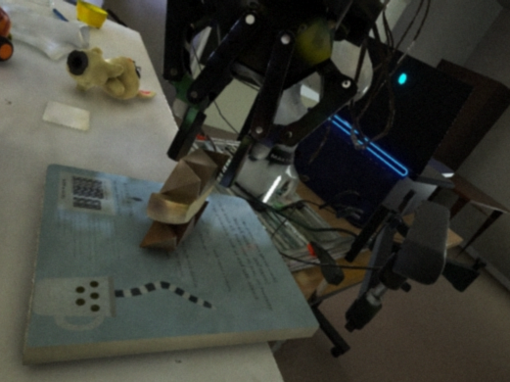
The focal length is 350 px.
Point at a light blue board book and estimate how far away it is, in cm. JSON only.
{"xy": [110, 293], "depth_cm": 19.4}
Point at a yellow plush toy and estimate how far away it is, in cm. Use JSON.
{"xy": [87, 65], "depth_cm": 40.1}
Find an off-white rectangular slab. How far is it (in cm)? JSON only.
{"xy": [54, 112], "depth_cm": 35.9}
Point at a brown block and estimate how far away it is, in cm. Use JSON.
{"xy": [157, 237], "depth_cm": 23.0}
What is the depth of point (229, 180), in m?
0.230
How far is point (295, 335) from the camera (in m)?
0.248
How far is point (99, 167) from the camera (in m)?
0.318
